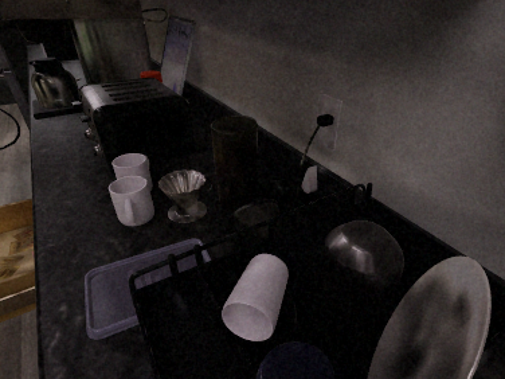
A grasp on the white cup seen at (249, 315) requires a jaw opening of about 5.0 centimeters.
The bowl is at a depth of 42.0 centimeters.
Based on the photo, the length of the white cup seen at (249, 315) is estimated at 9.1 centimeters.
